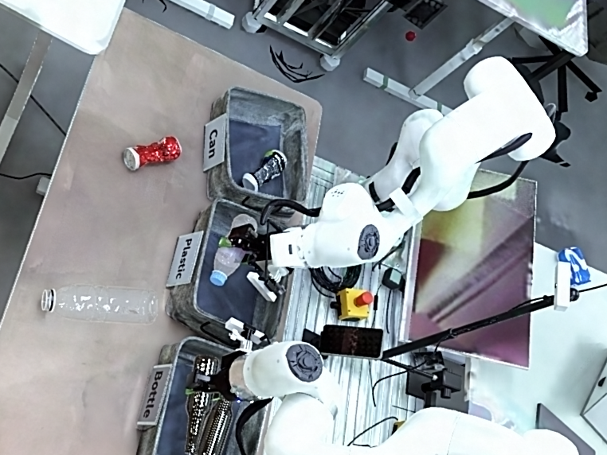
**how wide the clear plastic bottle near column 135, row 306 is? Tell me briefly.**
Around 0.07m, I'd say.

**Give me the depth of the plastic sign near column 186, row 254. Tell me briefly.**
Its depth is about 1.69m.

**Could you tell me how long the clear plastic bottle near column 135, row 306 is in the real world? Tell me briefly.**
I'd put the clear plastic bottle near column 135, row 306 at 0.23m.

